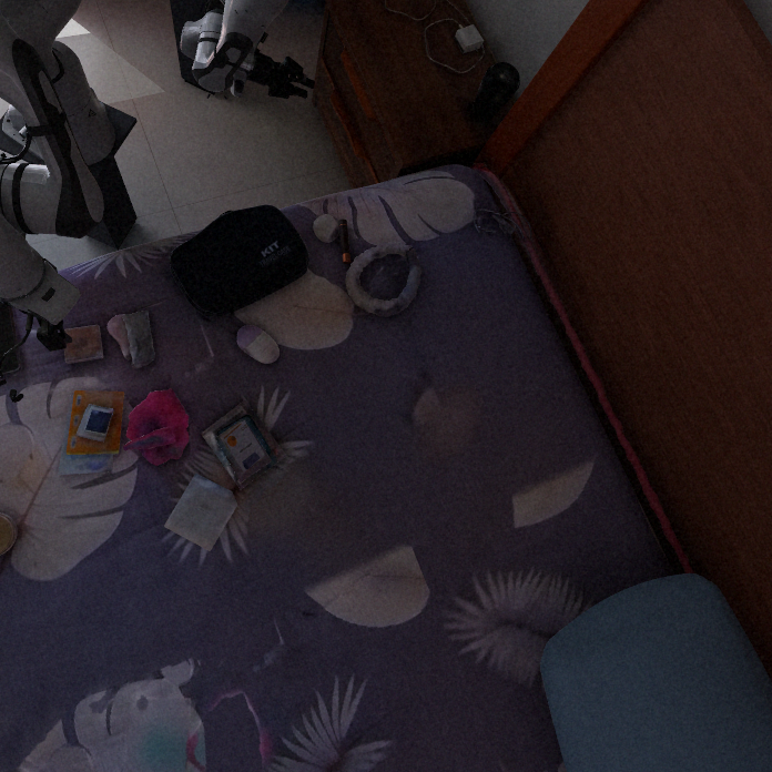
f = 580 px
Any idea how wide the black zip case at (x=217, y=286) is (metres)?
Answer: 0.265
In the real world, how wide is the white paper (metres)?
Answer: 0.100
